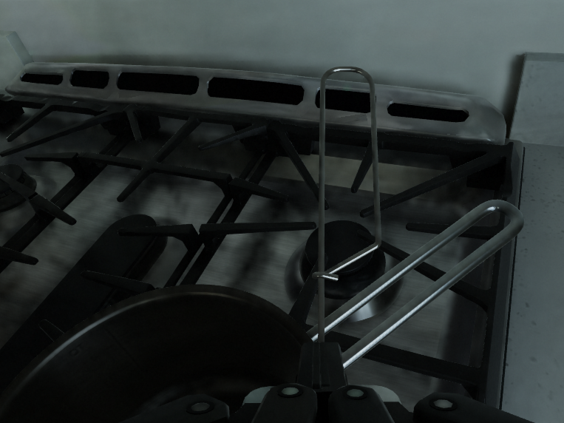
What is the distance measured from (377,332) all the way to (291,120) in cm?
37.4

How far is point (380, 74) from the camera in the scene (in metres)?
0.551

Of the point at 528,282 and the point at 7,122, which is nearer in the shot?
the point at 528,282

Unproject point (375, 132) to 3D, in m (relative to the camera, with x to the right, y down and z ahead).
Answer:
(0.036, -0.030, 0.174)

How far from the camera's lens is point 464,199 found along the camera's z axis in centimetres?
49.4

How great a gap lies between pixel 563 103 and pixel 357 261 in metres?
0.284

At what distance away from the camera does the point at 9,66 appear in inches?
31.82

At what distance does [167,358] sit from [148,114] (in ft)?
1.337

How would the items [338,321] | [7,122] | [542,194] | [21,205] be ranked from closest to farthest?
[338,321] → [542,194] → [21,205] → [7,122]

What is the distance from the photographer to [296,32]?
0.559 metres

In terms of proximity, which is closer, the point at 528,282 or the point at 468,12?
the point at 528,282

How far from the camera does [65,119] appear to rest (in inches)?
28.67

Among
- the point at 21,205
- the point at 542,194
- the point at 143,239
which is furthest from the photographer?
the point at 21,205

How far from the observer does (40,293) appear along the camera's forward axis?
20.89 inches

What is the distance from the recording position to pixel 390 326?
222 mm

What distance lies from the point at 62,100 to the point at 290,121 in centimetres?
35.8

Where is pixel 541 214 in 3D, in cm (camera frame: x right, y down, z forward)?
(25.8, 0.3, 43.5)

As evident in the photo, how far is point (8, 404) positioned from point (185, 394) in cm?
11.4

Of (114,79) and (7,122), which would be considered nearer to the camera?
(114,79)

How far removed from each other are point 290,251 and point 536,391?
26.9cm

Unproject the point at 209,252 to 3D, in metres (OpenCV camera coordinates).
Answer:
(-0.071, 0.041, 0.460)

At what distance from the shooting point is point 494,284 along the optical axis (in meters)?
0.338

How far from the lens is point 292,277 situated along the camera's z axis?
1.536 ft
